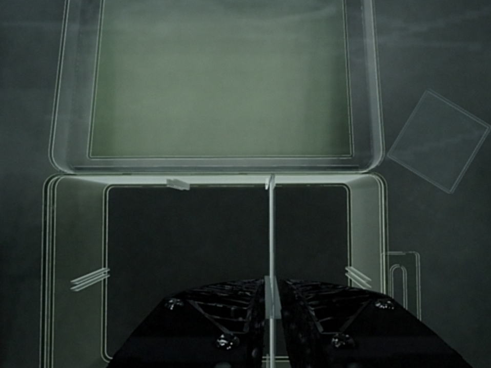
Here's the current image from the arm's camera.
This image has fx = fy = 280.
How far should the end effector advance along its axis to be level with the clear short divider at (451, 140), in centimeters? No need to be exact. 5 centimeters
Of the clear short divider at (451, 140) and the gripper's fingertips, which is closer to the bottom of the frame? the gripper's fingertips
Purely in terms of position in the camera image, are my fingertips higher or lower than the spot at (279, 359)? higher
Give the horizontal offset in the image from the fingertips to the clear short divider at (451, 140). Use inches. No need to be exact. right: 5 inches
